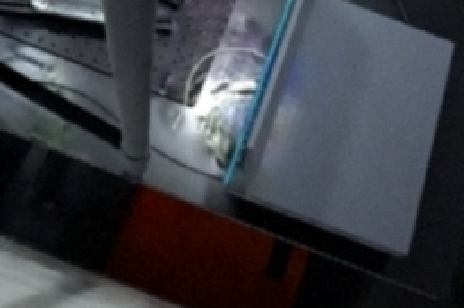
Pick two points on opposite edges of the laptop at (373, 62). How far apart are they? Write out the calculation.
True size ≈ 29.1 cm
Opposite edges: (281, 30), (445, 87)
Size in pixels = √((445 - 281)² + (87 - 30)²) = 174 px
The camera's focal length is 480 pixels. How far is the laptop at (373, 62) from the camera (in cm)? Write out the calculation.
Depth = focal length × true size / size in pixels = 480 × 29.1 / 174 = 80.3 cm
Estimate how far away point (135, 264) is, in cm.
152.8
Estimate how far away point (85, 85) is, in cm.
82.6
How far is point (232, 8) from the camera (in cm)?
88.2
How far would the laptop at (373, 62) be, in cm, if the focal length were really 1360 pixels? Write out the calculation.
Depth = focal length × true size / size in pixels = 1360 × 29.1 / 174 = 227.4 cm
